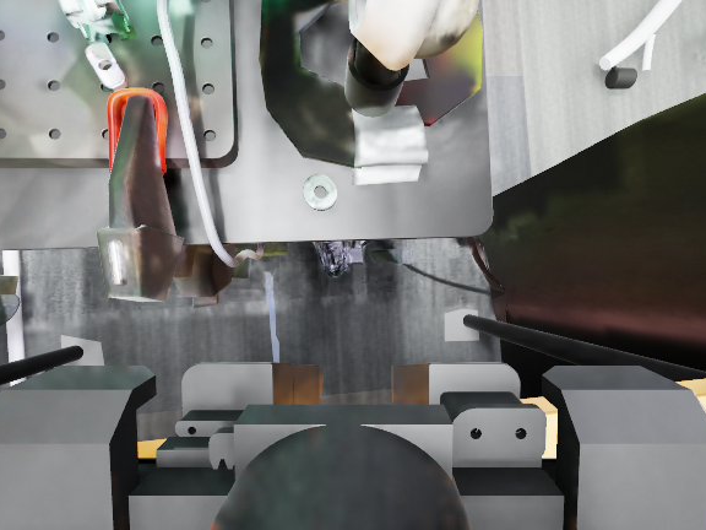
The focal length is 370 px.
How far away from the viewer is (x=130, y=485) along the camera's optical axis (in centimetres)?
9.6

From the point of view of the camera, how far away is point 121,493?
93 millimetres

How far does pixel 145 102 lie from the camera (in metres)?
0.187

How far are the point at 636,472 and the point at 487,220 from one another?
162 mm

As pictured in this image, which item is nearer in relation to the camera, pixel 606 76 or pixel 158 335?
pixel 158 335

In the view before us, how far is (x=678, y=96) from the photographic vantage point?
1159 mm

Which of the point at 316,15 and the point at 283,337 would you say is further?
the point at 283,337

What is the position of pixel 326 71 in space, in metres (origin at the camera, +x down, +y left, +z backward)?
(-0.115, 0.015, -0.222)

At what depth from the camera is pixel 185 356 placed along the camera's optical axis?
40.26 inches

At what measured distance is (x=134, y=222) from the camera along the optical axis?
0.168 m

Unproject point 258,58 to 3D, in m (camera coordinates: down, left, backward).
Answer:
(-0.121, 0.055, -0.220)

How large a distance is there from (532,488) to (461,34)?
143mm

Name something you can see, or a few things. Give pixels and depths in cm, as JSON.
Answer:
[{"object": "washer", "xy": [309, 185], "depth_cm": 21.6}, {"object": "clamp", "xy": [136, 268], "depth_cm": 16.5}, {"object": "flat metal plate", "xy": [115, 72], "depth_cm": 19.6}]

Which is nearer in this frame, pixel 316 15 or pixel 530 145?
pixel 316 15

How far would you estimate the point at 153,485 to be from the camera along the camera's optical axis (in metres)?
0.099

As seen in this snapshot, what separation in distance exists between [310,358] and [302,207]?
2.898 feet

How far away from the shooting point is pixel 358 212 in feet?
0.724

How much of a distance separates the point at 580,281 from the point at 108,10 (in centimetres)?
77.5
